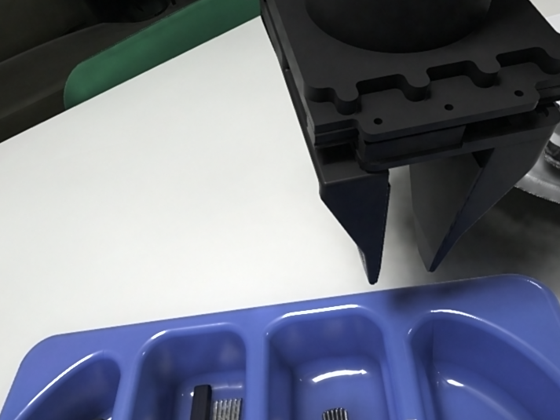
- point (93,42) or point (422,370) in front: Point (422,370).
- point (236,293) z distance from camera: 35.5 centimetres.
- distance camera to point (187,193): 44.6 centimetres.
- point (422,370) distance from point (51,116): 155.5 centimetres.
- range point (187,193) to point (235,294): 12.6 centimetres.
- point (185,269) distance to camera: 38.2 centimetres.
- direct distance point (185,269)–point (236,293): 5.0 centimetres.
